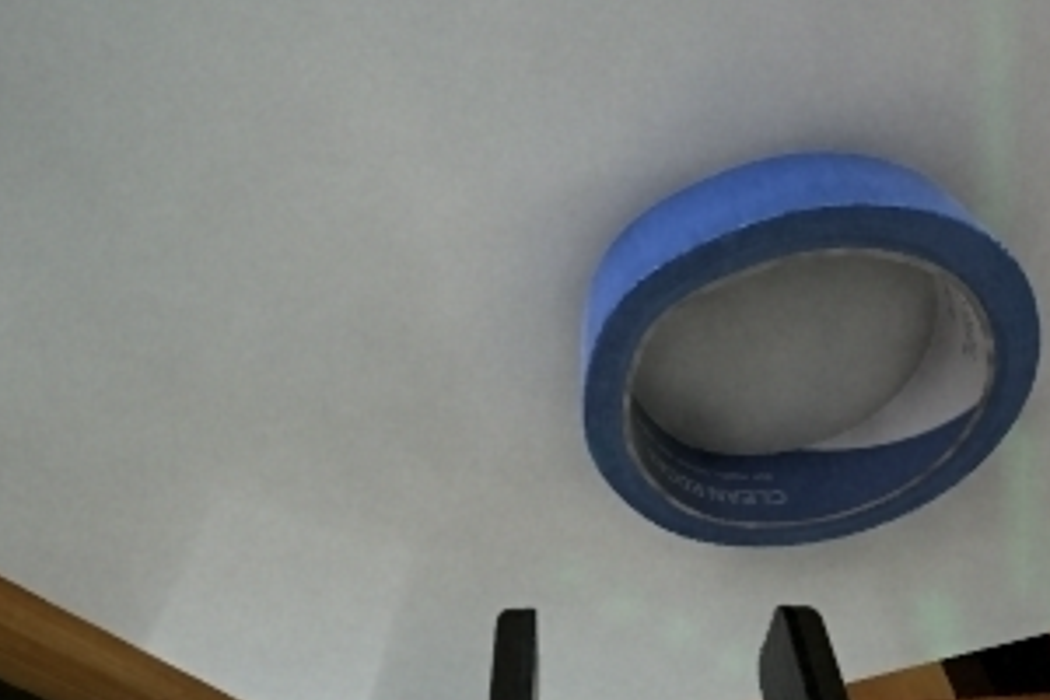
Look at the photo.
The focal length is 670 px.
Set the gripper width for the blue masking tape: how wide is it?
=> Just about 9 centimeters.
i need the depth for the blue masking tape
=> Approximately 16 centimeters.
